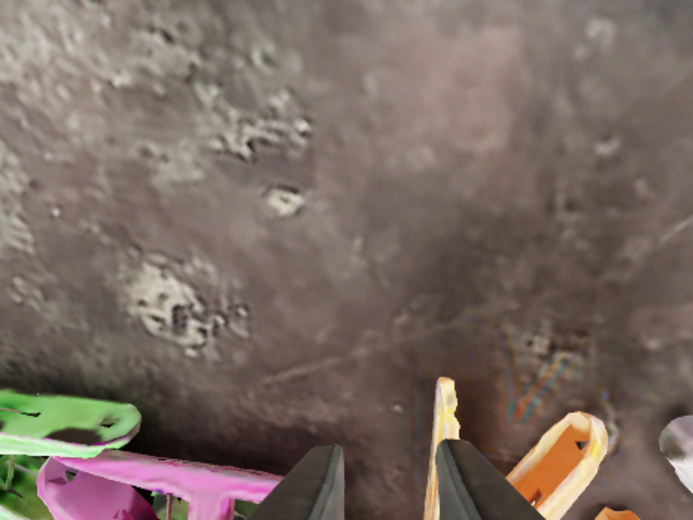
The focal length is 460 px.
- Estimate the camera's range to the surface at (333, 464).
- 0.065 m
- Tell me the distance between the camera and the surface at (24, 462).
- 0.106 m
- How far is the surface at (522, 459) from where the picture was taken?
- 0.094 m
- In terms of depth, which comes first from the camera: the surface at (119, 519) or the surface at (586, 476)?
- The surface at (586, 476)
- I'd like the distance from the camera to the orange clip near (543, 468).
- 0.091 m
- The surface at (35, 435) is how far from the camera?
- 0.089 m
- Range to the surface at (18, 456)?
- 0.106 m
